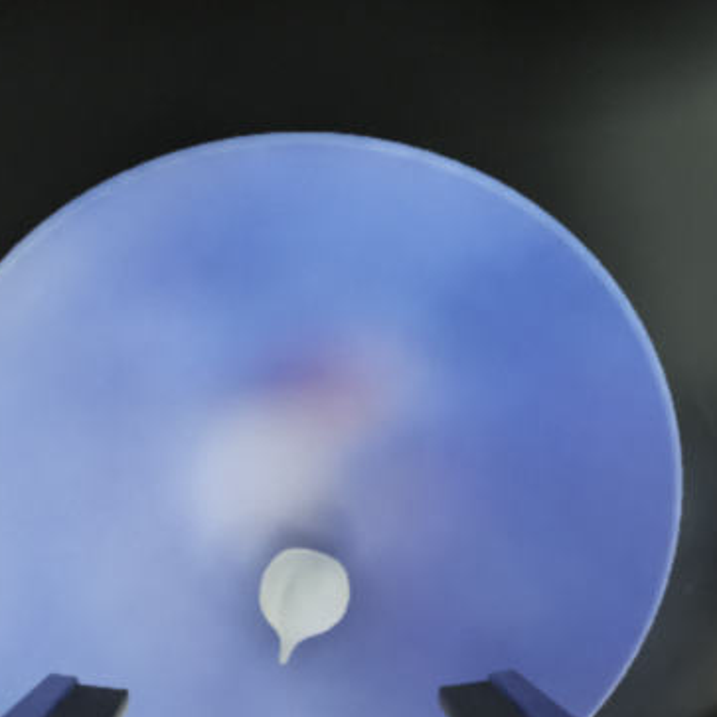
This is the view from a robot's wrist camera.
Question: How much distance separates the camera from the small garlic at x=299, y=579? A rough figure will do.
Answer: Somewhere near 13 cm.

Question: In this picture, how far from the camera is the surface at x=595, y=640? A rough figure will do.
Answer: Looks like 11 cm.

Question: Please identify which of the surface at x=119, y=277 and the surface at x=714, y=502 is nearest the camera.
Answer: The surface at x=119, y=277 is nearer the lens.

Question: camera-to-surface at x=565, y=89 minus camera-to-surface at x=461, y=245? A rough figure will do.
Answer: The surface at x=565, y=89 is 5 cm farther back.

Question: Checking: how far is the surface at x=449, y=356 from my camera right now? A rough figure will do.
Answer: 14 cm or so.

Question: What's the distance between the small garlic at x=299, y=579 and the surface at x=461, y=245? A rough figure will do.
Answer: Close to 9 cm.

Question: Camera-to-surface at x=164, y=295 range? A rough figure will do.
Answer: 12 cm, roughly.

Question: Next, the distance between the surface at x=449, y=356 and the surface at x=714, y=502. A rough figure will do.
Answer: It's about 14 cm.

